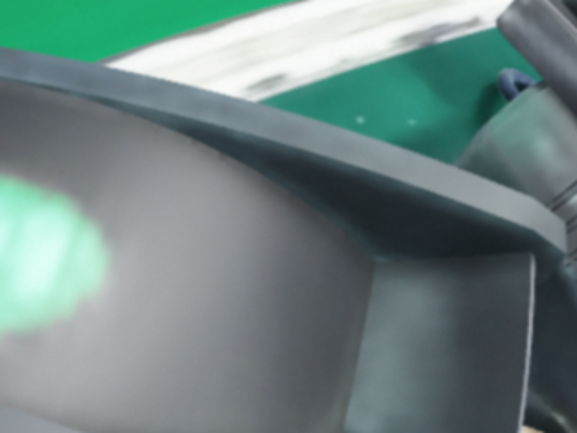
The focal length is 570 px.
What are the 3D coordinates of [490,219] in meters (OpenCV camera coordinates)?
(0.021, 0.000, 0.056)

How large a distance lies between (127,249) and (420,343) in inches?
1.32

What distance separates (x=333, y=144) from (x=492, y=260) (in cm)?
2.3

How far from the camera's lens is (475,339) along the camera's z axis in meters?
0.058

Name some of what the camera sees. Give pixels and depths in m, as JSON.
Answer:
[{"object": "black fan", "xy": [339, 363], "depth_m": 0.061}]

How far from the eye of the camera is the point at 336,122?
0.716 ft

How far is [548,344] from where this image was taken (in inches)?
5.02

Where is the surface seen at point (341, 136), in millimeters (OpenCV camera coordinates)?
(5, -8, 55)

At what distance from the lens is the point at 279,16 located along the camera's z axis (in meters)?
0.235

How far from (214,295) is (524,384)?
0.032m

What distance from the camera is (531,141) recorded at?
0.119 metres

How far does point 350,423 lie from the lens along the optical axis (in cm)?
6.0

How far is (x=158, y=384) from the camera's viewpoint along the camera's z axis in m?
0.045

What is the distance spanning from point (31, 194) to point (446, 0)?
0.267 m

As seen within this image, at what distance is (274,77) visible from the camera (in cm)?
21.7
